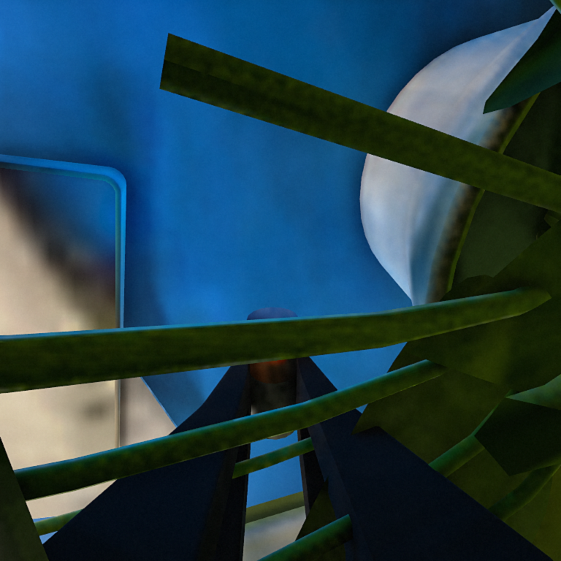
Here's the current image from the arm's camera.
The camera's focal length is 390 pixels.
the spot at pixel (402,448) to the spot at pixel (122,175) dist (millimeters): 151
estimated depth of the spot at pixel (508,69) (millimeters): 94
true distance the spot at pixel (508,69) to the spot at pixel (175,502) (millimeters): 112
